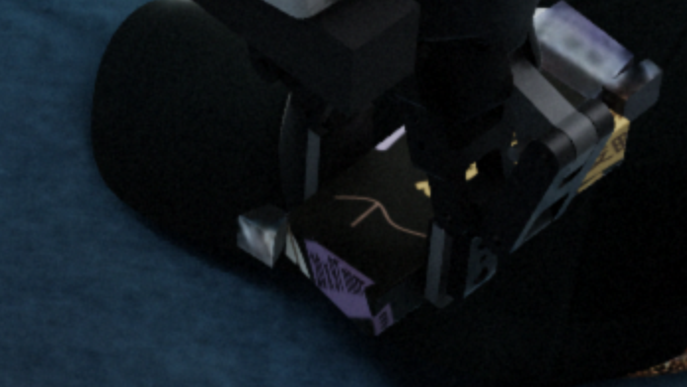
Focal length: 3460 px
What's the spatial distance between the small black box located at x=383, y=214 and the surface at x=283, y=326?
0.7 feet
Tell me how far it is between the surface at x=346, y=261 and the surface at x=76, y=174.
1.0 feet
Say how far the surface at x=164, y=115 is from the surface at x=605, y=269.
0.7 feet
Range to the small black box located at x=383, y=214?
3.5 feet
